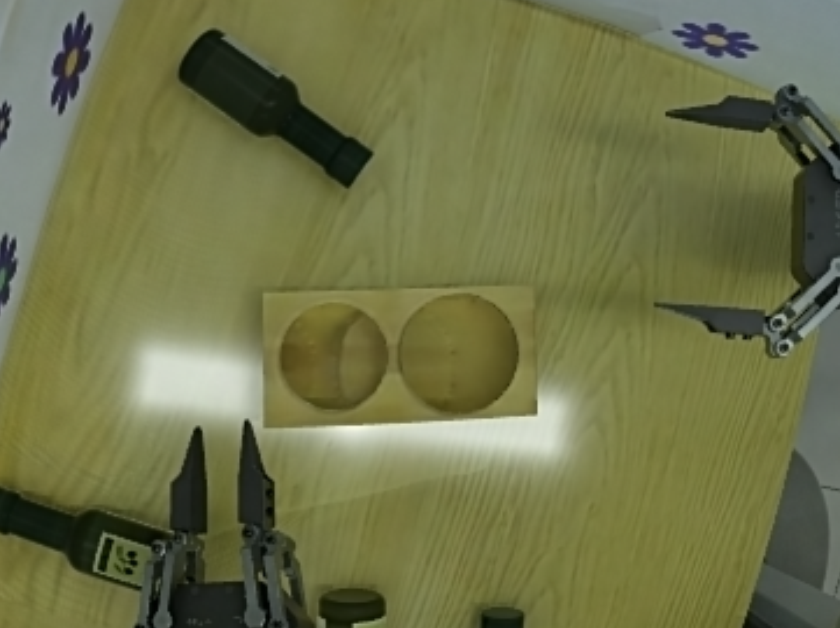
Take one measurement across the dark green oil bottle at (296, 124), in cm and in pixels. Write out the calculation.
Real size ≈ 14.5 cm
Opposite edges: (188, 47), (362, 171)
Apparent size = sqrt((362 - 188)^2 + (171 - 47)^2) = 214 px
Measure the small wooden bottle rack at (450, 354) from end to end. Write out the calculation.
Real size ≈ 17.7 cm
Opposite edges: (263, 360), (534, 352)
Apparent size = sqrt((534 - 263)^2 + (360 - 352)^2) = 271 px
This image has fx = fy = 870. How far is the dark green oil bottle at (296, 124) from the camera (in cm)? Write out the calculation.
Distance from the camera = focal length * real size / apparent size = 870 * 14.5 / 214 = 58.9 cm
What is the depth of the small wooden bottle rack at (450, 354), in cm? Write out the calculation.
Distance from the camera = focal length * real size / apparent size = 870 * 17.7 / 271 = 56.8 cm
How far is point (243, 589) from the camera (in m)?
0.410
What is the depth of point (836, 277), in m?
0.401
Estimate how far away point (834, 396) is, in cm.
137.7
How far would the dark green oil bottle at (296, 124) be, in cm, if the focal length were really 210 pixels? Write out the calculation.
Distance from the camera = focal length * real size / apparent size = 210 * 14.5 / 214 = 14.2 cm
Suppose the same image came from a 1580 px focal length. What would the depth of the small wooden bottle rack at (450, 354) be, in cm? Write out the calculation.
Distance from the camera = focal length * real size / apparent size = 1580 * 17.7 / 271 = 103.2 cm
